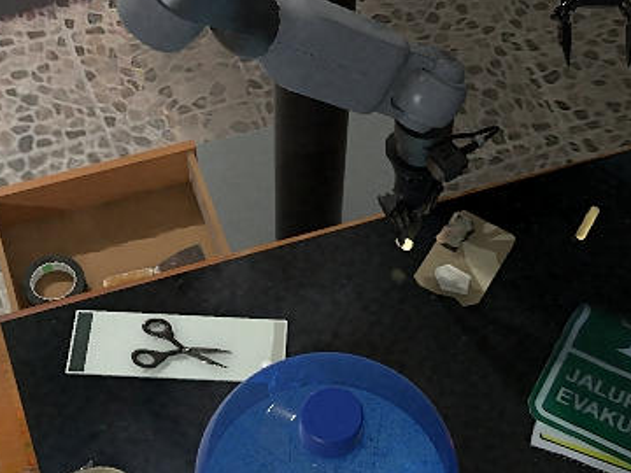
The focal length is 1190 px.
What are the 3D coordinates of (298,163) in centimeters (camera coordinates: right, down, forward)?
(-2.9, -12.6, 208.0)

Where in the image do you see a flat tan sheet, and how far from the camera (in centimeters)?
(482, 244), 176.5 centimeters

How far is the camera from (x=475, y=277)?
173.2 centimetres

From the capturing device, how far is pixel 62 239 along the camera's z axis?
1.95 metres

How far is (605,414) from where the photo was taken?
1610 mm

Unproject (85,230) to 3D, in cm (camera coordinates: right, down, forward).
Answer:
(-37.5, -1.0, 196.2)

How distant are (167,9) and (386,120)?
53.32 inches

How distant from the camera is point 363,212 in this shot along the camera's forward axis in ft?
7.86

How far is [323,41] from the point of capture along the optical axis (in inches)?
51.68

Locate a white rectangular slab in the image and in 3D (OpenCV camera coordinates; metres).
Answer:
(93,347), at (-0.306, 0.154, 1.653)

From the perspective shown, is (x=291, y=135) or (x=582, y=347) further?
(x=291, y=135)

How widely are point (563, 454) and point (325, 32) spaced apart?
664mm

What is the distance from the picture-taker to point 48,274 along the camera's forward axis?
191.3 cm

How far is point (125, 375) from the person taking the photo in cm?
163.1

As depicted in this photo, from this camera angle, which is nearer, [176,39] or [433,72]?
[176,39]

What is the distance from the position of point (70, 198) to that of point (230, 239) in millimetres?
462

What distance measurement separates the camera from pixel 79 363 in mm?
1637

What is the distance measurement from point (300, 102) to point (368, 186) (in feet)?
1.70

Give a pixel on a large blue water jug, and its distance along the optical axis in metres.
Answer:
[354,442], 1.077 metres

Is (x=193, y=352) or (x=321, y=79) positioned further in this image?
(x=193, y=352)
